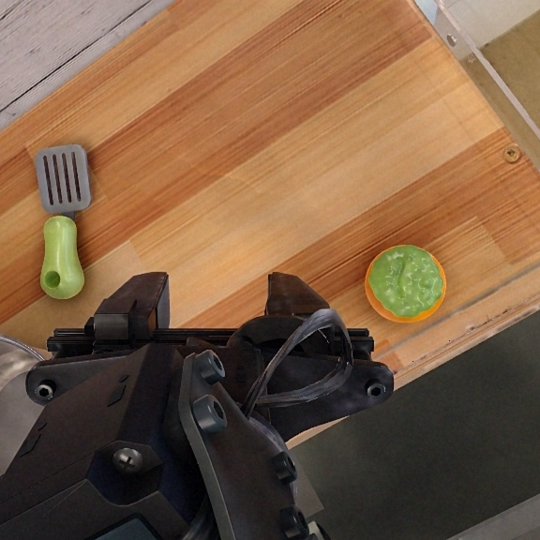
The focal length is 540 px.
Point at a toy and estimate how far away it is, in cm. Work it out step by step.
Pixel: (411, 290)
Endpoints: (364, 283), (446, 283)
Size in pixels = 446 - 364 = 82 px
Real size ≈ 3.7 cm
Distance = focal length * real size / size in pixels = 540 * 3.7 / 82 = 24.4 cm
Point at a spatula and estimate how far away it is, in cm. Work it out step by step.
Pixel: (63, 250)
Endpoints: (61, 145), (68, 298)
Size in pixels = sqrt((68 - 61)^2 + (298 - 145)^2) = 153 px
Real size ≈ 9.1 cm
Distance = focal length * real size / size in pixels = 540 * 9.1 / 153 = 32.1 cm
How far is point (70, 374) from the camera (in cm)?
14.8
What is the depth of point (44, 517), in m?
0.067
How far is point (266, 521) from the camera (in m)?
0.075
